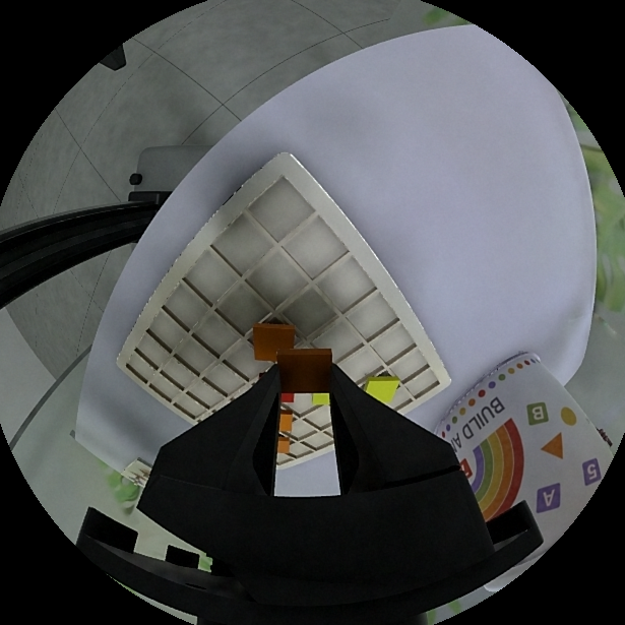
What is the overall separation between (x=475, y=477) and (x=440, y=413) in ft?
0.279

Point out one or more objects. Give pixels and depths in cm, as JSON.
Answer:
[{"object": "orange square tile", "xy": [299, 374], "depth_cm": 10.8}]

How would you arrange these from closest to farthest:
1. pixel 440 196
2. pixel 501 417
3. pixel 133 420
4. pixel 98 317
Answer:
1. pixel 440 196
2. pixel 501 417
3. pixel 133 420
4. pixel 98 317

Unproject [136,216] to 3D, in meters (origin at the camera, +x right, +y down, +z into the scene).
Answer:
(-0.440, -0.240, 0.419)

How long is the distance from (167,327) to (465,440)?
0.935 ft

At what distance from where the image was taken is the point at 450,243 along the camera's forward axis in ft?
0.417

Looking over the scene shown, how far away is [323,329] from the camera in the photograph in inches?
5.67

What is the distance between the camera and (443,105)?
0.276 feet

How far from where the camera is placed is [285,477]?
259 millimetres

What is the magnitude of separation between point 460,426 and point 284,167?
266 mm

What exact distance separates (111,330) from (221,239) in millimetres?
139

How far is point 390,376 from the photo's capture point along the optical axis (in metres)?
0.165

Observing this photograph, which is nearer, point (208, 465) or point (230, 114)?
point (208, 465)

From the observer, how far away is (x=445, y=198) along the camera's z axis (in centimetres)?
11.4

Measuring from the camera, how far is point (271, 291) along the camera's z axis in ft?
0.447

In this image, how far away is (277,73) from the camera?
517 millimetres

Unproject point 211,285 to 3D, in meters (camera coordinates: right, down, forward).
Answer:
(-0.062, -0.017, 0.132)

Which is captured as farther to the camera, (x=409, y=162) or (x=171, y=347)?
(x=171, y=347)
